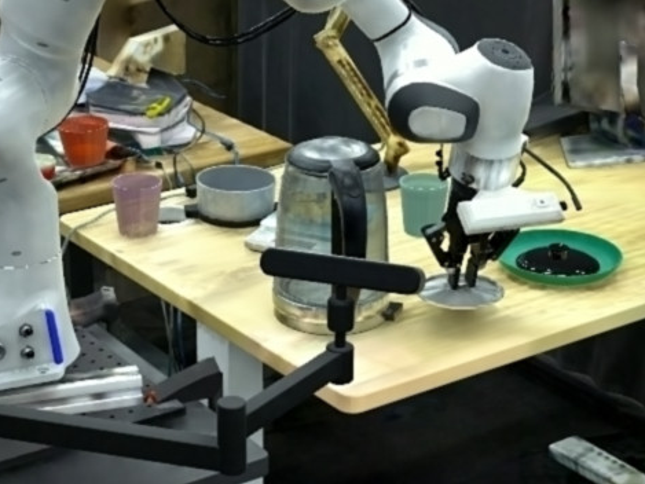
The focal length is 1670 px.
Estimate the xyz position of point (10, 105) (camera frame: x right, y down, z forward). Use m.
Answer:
(-0.361, -0.158, 1.932)

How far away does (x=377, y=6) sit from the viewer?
2059 millimetres

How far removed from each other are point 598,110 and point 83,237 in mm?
955

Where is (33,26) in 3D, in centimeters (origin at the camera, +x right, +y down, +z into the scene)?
(-33.0, -24.6, 191.1)

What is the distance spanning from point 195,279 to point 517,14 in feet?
4.842

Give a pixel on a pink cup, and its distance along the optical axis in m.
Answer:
(131, 200), 2.459 m

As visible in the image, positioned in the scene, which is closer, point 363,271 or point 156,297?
point 363,271

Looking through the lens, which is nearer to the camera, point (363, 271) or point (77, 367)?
point (363, 271)

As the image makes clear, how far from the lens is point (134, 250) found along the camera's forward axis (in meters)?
2.448

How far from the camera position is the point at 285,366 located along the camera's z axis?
211.9 cm

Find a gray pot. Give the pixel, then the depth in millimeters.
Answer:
(255, 193), 2518 millimeters

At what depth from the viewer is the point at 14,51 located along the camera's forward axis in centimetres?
200.4

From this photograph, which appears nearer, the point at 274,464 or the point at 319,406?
the point at 274,464

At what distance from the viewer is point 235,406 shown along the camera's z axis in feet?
5.271

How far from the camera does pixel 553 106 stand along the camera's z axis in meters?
3.005

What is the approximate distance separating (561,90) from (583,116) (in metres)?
0.111

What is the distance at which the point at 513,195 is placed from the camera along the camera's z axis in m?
2.086

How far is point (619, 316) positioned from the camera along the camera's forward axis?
227.1cm

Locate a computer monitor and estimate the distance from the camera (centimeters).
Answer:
(636, 74), 287.3 centimeters

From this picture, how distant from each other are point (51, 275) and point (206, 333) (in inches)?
13.35
